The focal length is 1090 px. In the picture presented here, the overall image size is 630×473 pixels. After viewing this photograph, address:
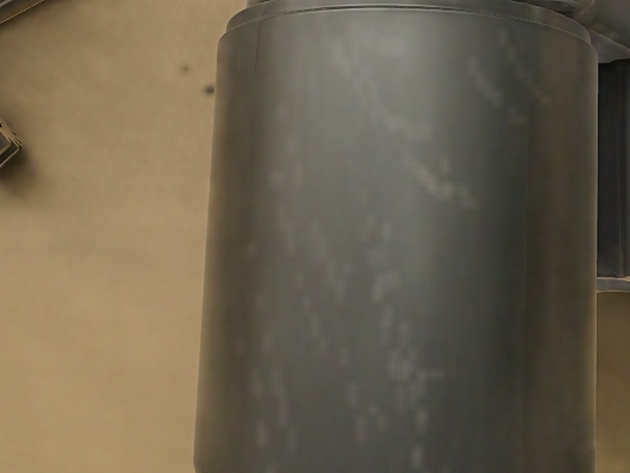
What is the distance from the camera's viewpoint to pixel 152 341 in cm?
24.5

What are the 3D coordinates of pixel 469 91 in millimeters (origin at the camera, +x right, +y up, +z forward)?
(17, 16, 117)

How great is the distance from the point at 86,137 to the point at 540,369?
0.16m

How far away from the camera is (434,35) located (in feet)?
0.38

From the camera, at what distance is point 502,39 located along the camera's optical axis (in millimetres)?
118

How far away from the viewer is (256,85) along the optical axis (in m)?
0.12

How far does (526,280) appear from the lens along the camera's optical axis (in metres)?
0.12

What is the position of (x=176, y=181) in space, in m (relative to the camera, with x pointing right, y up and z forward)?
(-0.031, 0.013, 0.251)

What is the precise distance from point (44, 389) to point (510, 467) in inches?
6.07

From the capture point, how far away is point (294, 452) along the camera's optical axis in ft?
0.39

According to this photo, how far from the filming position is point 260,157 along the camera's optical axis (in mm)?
123

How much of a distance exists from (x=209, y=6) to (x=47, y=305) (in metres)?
0.08

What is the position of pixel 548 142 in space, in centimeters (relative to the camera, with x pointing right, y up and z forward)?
(2.6, 1.1, 12.1)

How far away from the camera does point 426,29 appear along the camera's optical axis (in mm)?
117

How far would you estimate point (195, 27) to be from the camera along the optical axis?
0.844ft
